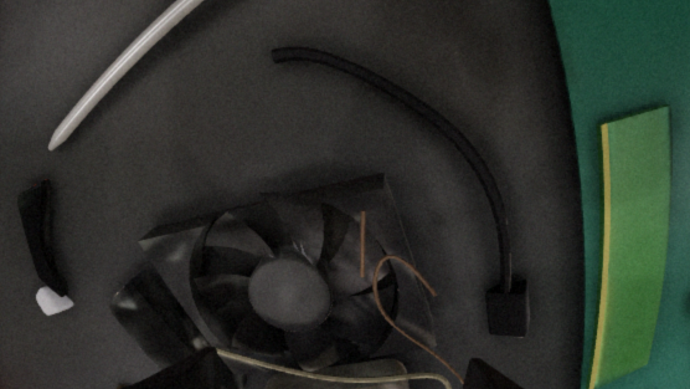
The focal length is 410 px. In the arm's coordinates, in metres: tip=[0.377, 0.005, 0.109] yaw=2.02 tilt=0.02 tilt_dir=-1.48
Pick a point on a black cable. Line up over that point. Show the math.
Black cable: pixel (500, 310)
Where the gripper would land: (349, 280)
Offset right in the image: about 0.067 m
Offset up in the image: about -0.011 m
Image right, in the arm's axes = (cos(yaw), sin(yaw)) = (cos(2.02), sin(2.02)) = (-0.434, 0.901)
Image up, in the arm's axes = (-sin(yaw), cos(yaw)) = (-0.901, -0.434)
Move = offset right * image right + offset up * image up = 0.067 * (-0.434, 0.901) + (-0.011) * (-0.901, -0.434) = (-0.019, 0.065) m
New position = tip + move = (0.377, 0.005) + (-0.019, 0.065) = (0.358, 0.070) m
Length of the move = sqrt((-0.019)^2 + 0.065^2) = 0.068 m
Lined up before the move (within 0.02 m)? 0.068 >= 0.02, so no
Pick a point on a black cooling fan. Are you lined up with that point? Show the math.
Black cooling fan: pixel (237, 283)
Where the gripper would land: (349, 280)
Offset right in the image: about -0.045 m
Offset up in the image: about -0.002 m
Image right, in the arm's axes = (cos(yaw), sin(yaw)) = (cos(2.02), sin(2.02)) = (-0.434, 0.901)
Image up, in the arm's axes = (-sin(yaw), cos(yaw)) = (-0.901, -0.434)
Move = offset right * image right + offset up * image up = -0.045 * (-0.434, 0.901) + (-0.002) * (-0.901, -0.434) = (0.021, -0.040) m
New position = tip + move = (0.377, 0.005) + (0.021, -0.040) = (0.398, -0.035) m
Length of the move = sqrt(0.021^2 + (-0.040)^2) = 0.045 m
Lined up (within 0.02 m)? 0.045 >= 0.02, so no
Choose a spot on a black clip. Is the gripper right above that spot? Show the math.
Black clip: pixel (36, 215)
Where the gripper would land: (349, 280)
Offset right in the image: about -0.153 m
Offset up in the image: about 0.023 m
Image right, in the arm's axes = (cos(yaw), sin(yaw)) = (cos(2.02), sin(2.02)) = (-0.434, 0.901)
Image up, in the arm's axes = (-sin(yaw), cos(yaw)) = (-0.901, -0.434)
Move = offset right * image right + offset up * image up = -0.153 * (-0.434, 0.901) + 0.023 * (-0.901, -0.434) = (0.046, -0.148) m
New position = tip + move = (0.377, 0.005) + (0.046, -0.148) = (0.423, -0.143) m
Length of the move = sqrt(0.046^2 + (-0.148)^2) = 0.155 m
Lined up (within 0.02 m)? 0.155 >= 0.02, so no
